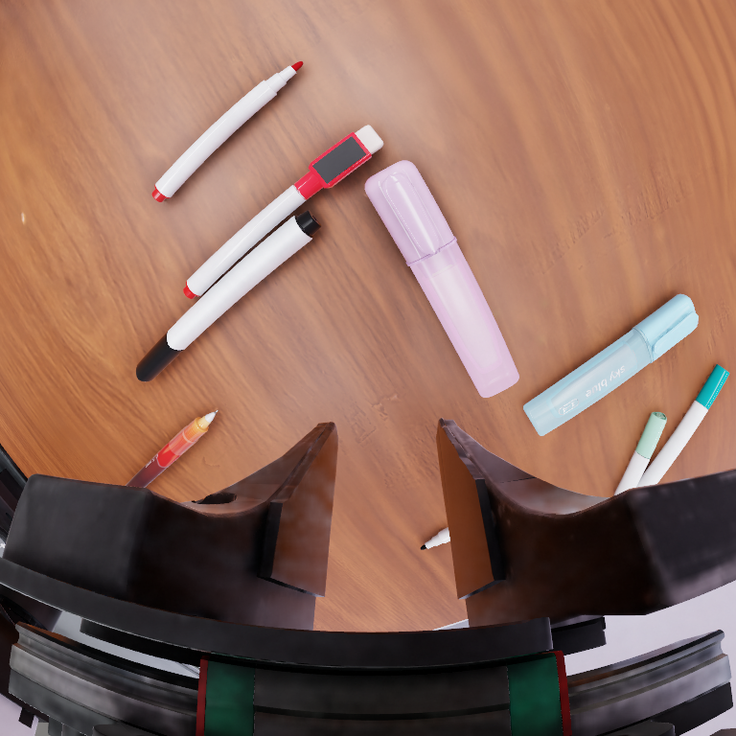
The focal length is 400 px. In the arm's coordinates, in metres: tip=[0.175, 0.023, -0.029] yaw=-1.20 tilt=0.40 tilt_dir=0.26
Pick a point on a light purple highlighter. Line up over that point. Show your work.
Light purple highlighter: at (492, 378)
Going straight down, the gripper lands at: (377, 350)
Error right in the image ≈ 0.055 m
Error up in the image ≈ -0.012 m
Image right, in the arm's axes = (cos(yaw), sin(yaw)) = (cos(-1.20), sin(-1.20)) = (0.362, -0.932)
Image up, in the arm's axes = (-sin(yaw), cos(yaw)) = (0.932, 0.362)
Move = error right * image right + error up * image up = 0.055 * (0.362, -0.932) + (-0.012) * (0.932, 0.362) = (0.009, -0.056) m
Goal = tip + move = (0.175, 0.023) + (0.009, -0.056) = (0.184, -0.033) m
Distance to move = sqrt(0.009^2 + (-0.056)^2) = 0.057 m
Lined up to begin with (within 0.02 m)? 0.057 >= 0.02, so no
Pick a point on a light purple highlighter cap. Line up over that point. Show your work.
Light purple highlighter cap: at (405, 222)
Going straight down, the gripper lands at: (377, 350)
Error right in the image ≈ 0.013 m
Error up in the image ≈ 0.063 m
Image right, in the arm's axes = (cos(yaw), sin(yaw)) = (cos(-1.20), sin(-1.20)) = (0.362, -0.932)
Image up, in the arm's axes = (-sin(yaw), cos(yaw)) = (0.932, 0.362)
Move = error right * image right + error up * image up = 0.013 * (0.362, -0.932) + 0.063 * (0.932, 0.362) = (0.063, 0.011) m
Goal = tip + move = (0.175, 0.023) + (0.063, 0.011) = (0.238, 0.034) m
Distance to move = sqrt(0.063^2 + 0.011^2) = 0.064 m
Lined up to begin with (within 0.02 m)? 0.064 >= 0.02, so no
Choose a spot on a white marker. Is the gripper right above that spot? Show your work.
White marker: at (165, 189)
Going straight down, the gripper lands at: (377, 350)
Error right in the image ≈ -0.092 m
Error up in the image ≈ 0.087 m
Image right, in the arm's axes = (cos(yaw), sin(yaw)) = (cos(-1.20), sin(-1.20)) = (0.362, -0.932)
Image up, in the arm's axes = (-sin(yaw), cos(yaw)) = (0.932, 0.362)
Move = error right * image right + error up * image up = -0.092 * (0.362, -0.932) + 0.087 * (0.932, 0.362) = (0.048, 0.117) m
Goal = tip + move = (0.175, 0.023) + (0.048, 0.117) = (0.223, 0.140) m
Distance to move = sqrt(0.048^2 + 0.117^2) = 0.126 m
Lined up (within 0.02 m)? 0.126 >= 0.02, so no
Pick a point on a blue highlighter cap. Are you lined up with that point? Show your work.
Blue highlighter cap: at (657, 331)
Going straight down, the gripper lands at: (377, 350)
Error right in the image ≈ 0.152 m
Error up in the image ≈ 0.012 m
Image right, in the arm's axes = (cos(yaw), sin(yaw)) = (cos(-1.20), sin(-1.20)) = (0.362, -0.932)
Image up, in the arm's axes = (-sin(yaw), cos(yaw)) = (0.932, 0.362)
Move = error right * image right + error up * image up = 0.152 * (0.362, -0.932) + 0.012 * (0.932, 0.362) = (0.066, -0.137) m
Goal = tip + move = (0.175, 0.023) + (0.066, -0.137) = (0.241, -0.114) m
Distance to move = sqrt(0.066^2 + (-0.137)^2) = 0.152 m
Lined up (within 0.02 m)? 0.152 >= 0.02, so no
